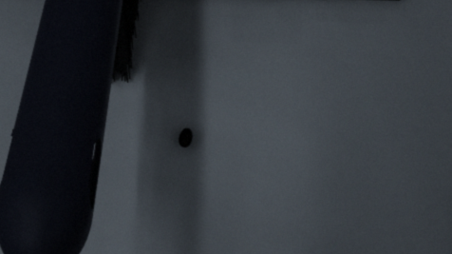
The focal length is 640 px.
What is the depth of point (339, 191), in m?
0.34
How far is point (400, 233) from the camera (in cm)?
33.4
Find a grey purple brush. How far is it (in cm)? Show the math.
Pixel: (37, 160)
Edges: (25, 81), (108, 102)
Size in pixels = sqrt((108 - 25)^2 + (102 - 81)^2) = 86 px
Real size: about 2.8 cm
Distance = focal length * real size / size in pixels = 640 * 2.8 / 86 = 20.8 cm
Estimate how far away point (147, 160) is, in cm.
34.8
